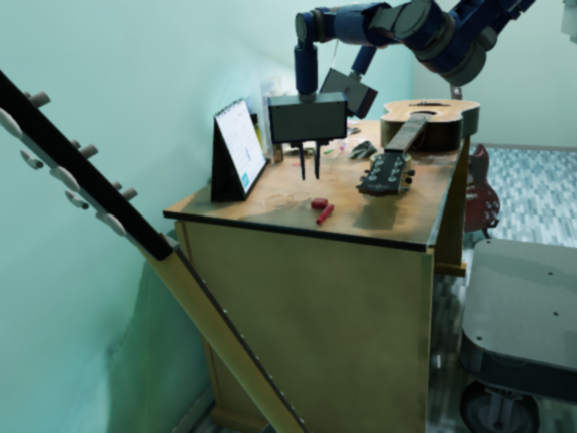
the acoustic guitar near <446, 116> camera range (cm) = 122.6
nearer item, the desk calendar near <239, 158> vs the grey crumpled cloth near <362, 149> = desk calendar
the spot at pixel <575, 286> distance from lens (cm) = 99.4
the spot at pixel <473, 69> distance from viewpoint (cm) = 55.8
